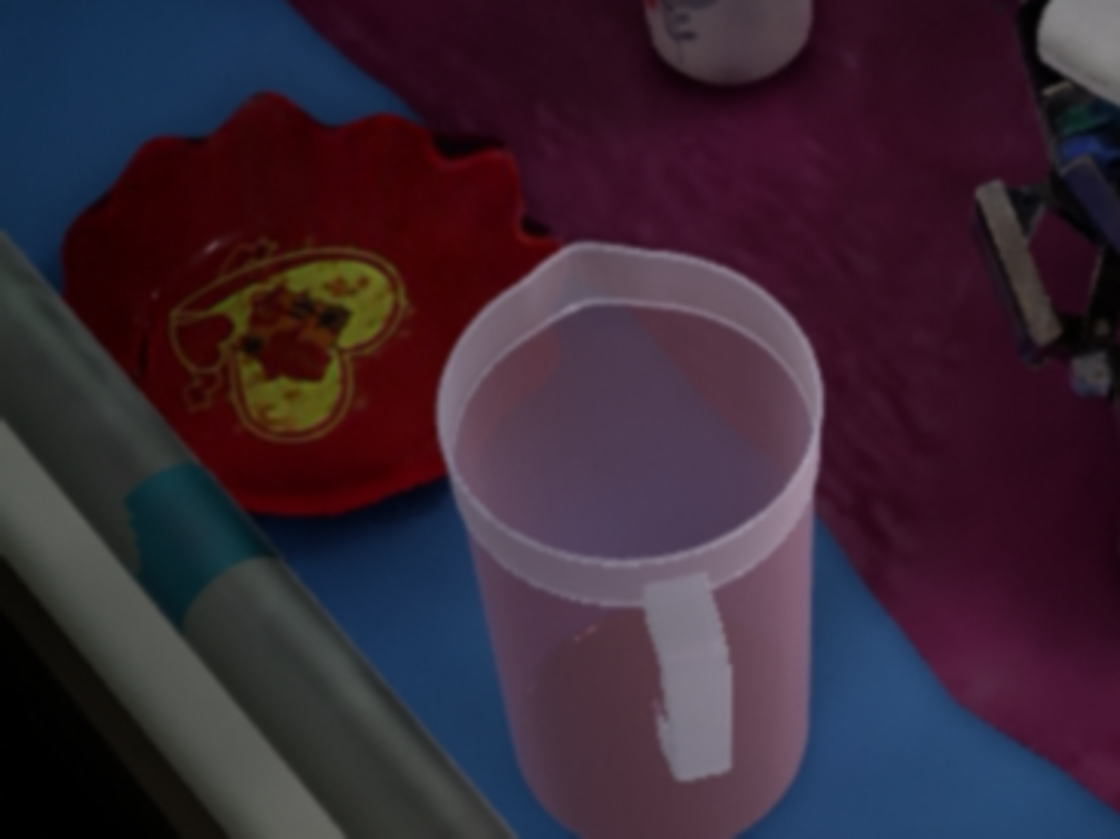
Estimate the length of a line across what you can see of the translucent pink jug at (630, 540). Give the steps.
Physical size ~ 11.2 cm
Endpoints: (468, 540), (810, 540)
Size in pixels = 810 - 468 = 342 px
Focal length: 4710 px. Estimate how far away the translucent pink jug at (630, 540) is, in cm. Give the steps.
Depth = focal length * physical size / size in pixels = 4710 * 11.2 / 342 = 154.2 cm
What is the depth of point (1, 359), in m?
1.491
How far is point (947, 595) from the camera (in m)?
1.709
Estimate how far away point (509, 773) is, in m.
1.665
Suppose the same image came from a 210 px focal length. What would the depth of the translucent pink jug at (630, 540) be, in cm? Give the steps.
Depth = focal length * physical size / size in pixels = 210 * 11.2 / 342 = 6.9 cm
